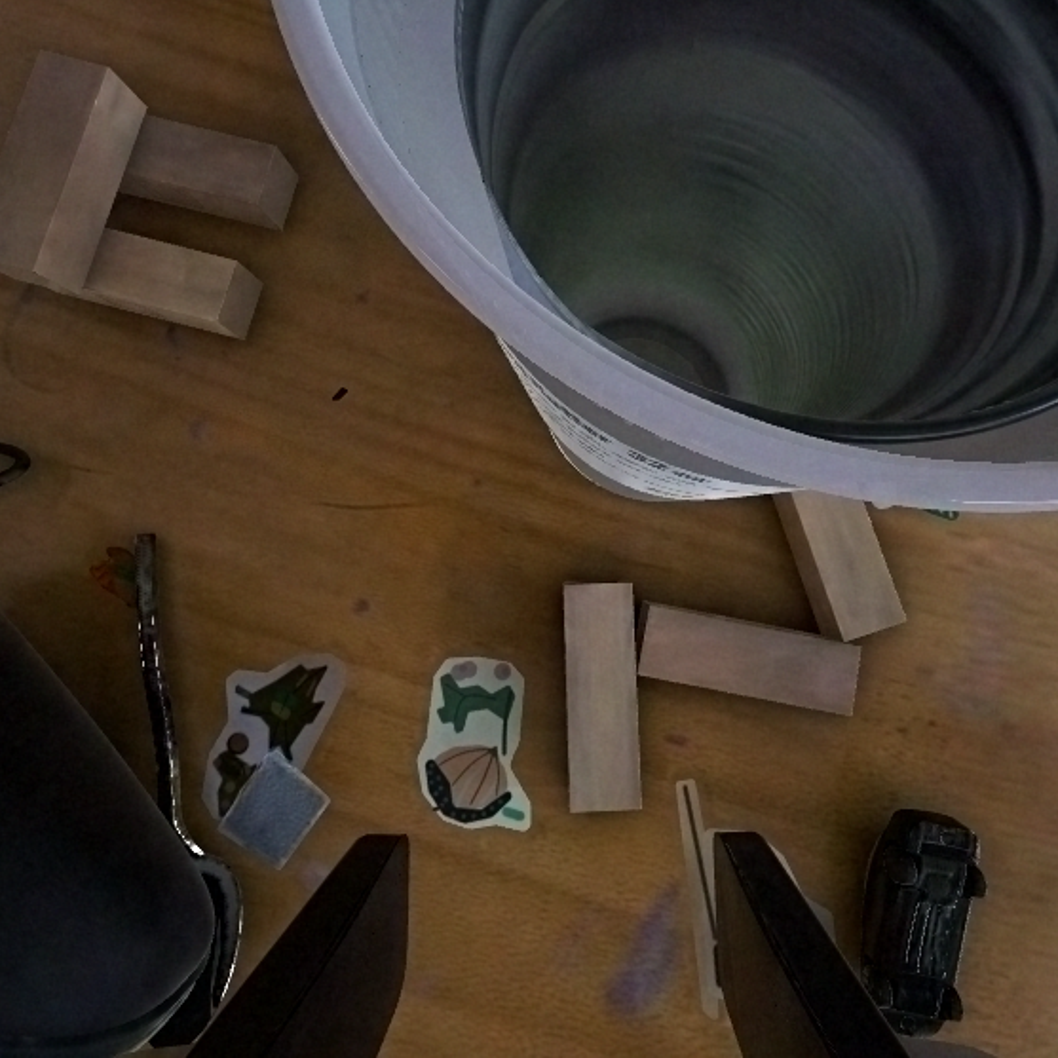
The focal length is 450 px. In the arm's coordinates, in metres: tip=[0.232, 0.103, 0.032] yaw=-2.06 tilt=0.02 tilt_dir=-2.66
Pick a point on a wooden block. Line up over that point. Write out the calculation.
Wooden block: pixel (73, 166)
Spot straight below the gripper: (565, 684)
Error right in the picture ≈ -0.165 m
Error up in the picture ≈ 0.177 m
Picture right, in the arm's axes = (cos(yaw), sin(yaw)) = (cos(-2.06), sin(-2.06)) = (-0.470, -0.883)
Picture up, in the arm's axes = (-sin(yaw), cos(yaw)) = (0.883, -0.470)
Move = error right * picture right + error up * picture up = -0.165 * (-0.470, -0.883) + 0.177 * (0.883, -0.470) = (0.234, 0.063) m
Target = tip + move = (0.232, 0.103) + (0.234, 0.063) = (0.466, 0.166) m
Length of the move = sqrt(0.234^2 + 0.063^2) = 0.242 m
Lined up before the move (within 0.02 m)? 0.242 >= 0.02, so no
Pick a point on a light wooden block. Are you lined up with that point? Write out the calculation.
Light wooden block: pixel (591, 760)
Spot straight below the gripper: (565, 684)
Error right in the picture ≈ 0.010 m
Error up in the picture ≈ -0.021 m
Picture right, in the arm's axes = (cos(yaw), sin(yaw)) = (cos(-2.06), sin(-2.06)) = (-0.470, -0.883)
Picture up, in the arm's axes = (-sin(yaw), cos(yaw)) = (0.883, -0.470)
Move = error right * picture right + error up * picture up = 0.010 * (-0.470, -0.883) + (-0.021) * (0.883, -0.470) = (-0.023, 0.001) m
Target = tip + move = (0.232, 0.103) + (-0.023, 0.001) = (0.209, 0.104) m
Length of the move = sqrt((-0.023)^2 + 0.001^2) = 0.023 m
Lined up (within 0.02 m)? 0.023 >= 0.02, so no
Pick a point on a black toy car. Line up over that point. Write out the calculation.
Black toy car: pixel (903, 927)
Spot straight below the gripper: (565, 684)
Error right in the picture ≈ 0.111 m
Error up in the picture ≈ -0.071 m
Picture right, in the arm's axes = (cos(yaw), sin(yaw)) = (cos(-2.06), sin(-2.06)) = (-0.470, -0.883)
Picture up, in the arm's axes = (-sin(yaw), cos(yaw)) = (0.883, -0.470)
Move = error right * picture right + error up * picture up = 0.111 * (-0.470, -0.883) + (-0.071) * (0.883, -0.470) = (-0.115, -0.065) m
Target = tip + move = (0.232, 0.103) + (-0.115, -0.065) = (0.117, 0.038) m
Length of the move = sqrt((-0.115)^2 + (-0.065)^2) = 0.132 m
Lined up before the move (within 0.02 m)? 0.132 >= 0.02, so no
